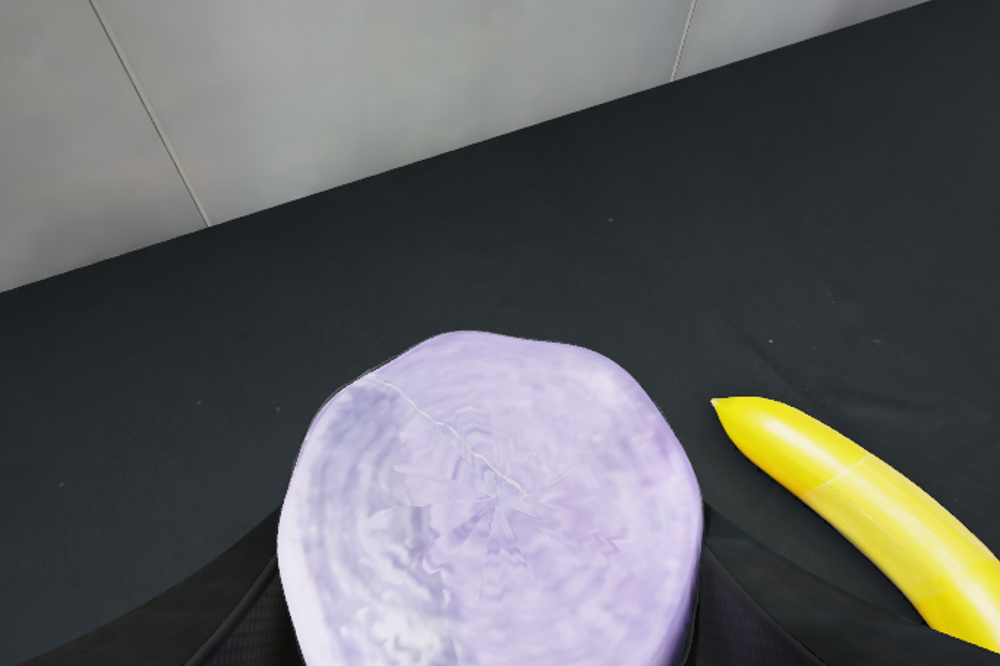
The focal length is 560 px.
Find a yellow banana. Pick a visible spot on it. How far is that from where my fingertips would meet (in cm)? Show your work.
Where the fingertips would meet: at (485, 492), depth ≈ 12.4 cm
Yellow banana: at (996, 606), depth ≈ 21.1 cm
Ahead = object depth - fingertip depth = 21.1 - 12.4 = 8.7 cm
Right of the fingertips ≈ 19.2 cm
Down from the fingertips ≈ 6.4 cm
Distance = √(ahead² + right² + down²) = √(8.7² + 19.2² + 6.4²) = 22.0 cm
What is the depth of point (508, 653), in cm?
7.1
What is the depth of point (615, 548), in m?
0.08
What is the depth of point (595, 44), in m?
0.43
